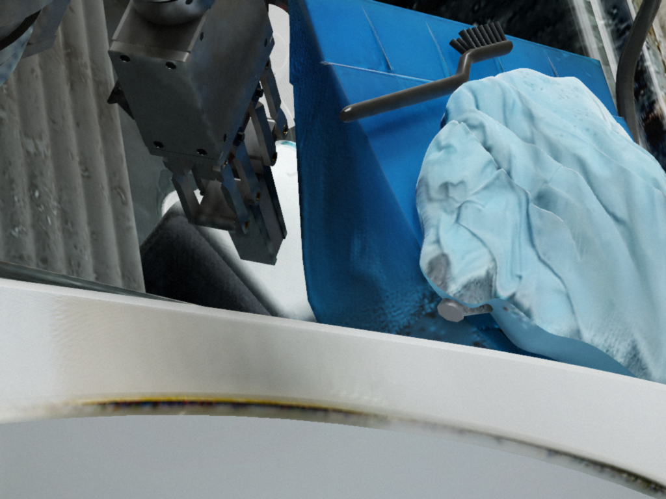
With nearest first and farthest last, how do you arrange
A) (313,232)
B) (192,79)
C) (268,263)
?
1. (192,79)
2. (313,232)
3. (268,263)

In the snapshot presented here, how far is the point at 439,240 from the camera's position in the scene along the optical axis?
0.935 metres

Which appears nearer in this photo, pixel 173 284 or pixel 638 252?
pixel 638 252

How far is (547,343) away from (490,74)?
0.649ft

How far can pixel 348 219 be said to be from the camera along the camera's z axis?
97.0cm

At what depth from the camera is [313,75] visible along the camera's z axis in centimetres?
98.9

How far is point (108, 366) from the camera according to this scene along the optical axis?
2.347ft

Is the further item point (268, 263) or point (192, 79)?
point (268, 263)

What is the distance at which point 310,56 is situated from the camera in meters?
0.991

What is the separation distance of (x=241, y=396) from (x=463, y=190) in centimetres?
24.5

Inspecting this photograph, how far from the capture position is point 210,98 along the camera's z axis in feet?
3.081

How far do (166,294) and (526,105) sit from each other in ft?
1.061

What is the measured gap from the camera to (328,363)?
2.517ft

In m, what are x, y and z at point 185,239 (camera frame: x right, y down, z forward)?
(-0.088, -0.006, 1.195)

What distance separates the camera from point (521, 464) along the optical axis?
0.809 metres

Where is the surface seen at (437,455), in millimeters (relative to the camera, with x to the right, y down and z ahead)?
(42, 83, 796)

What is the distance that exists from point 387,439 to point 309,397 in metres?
0.043
